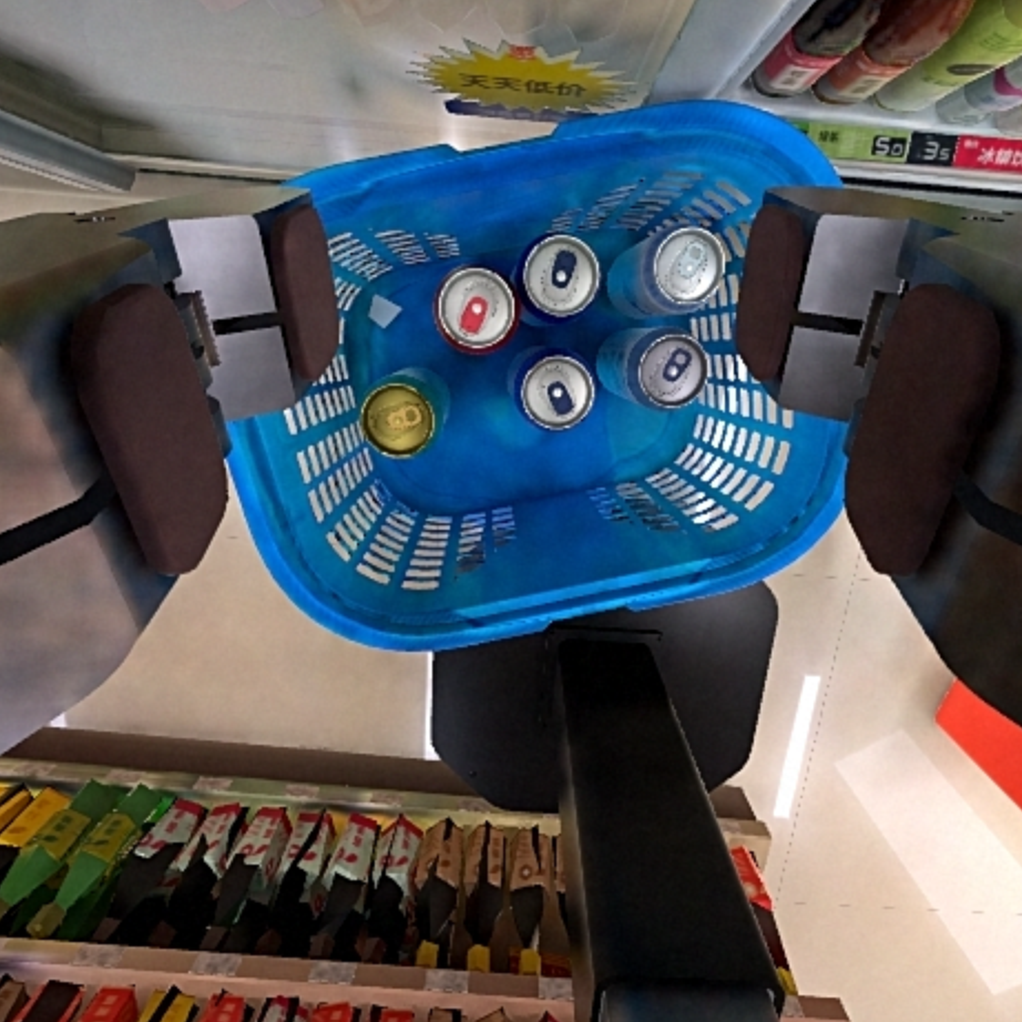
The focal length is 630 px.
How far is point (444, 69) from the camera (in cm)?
35.3
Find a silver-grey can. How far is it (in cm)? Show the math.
Location: (677, 369)
Endpoints: (652, 328), (652, 410)
Span in the image = 410 - 328 = 82 px
Actual span ≈ 6.3 cm
Distance = focal length * actual span / span in the image = 630 * 6.3 / 82 = 48.4 cm
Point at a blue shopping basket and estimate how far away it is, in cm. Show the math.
Location: (413, 189)
Endpoints: (501, 144), (589, 613)
Span in the image = sqrt((589 - 501)^2 + (613 - 144)^2) = 477 px
Actual span ≈ 30.2 cm
Distance = focal length * actual span / span in the image = 630 * 30.2 / 477 = 39.9 cm
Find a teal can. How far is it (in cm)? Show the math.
Location: (389, 424)
Endpoints: (359, 412), (447, 412)
Span in the image = 447 - 359 = 88 px
Actual span ≈ 6.7 cm
Distance = focal length * actual span / span in the image = 630 * 6.7 / 88 = 48.0 cm
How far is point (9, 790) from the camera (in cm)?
111.6
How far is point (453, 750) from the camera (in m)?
1.013
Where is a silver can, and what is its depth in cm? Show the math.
Location: (650, 289)
Endpoints: (645, 239), (689, 312)
Span in the image = sqrt((689 - 645)^2 + (312 - 239)^2) = 85 px
Actual span ≈ 6.4 cm
Distance = focal length * actual span / span in the image = 630 * 6.4 / 85 = 47.4 cm
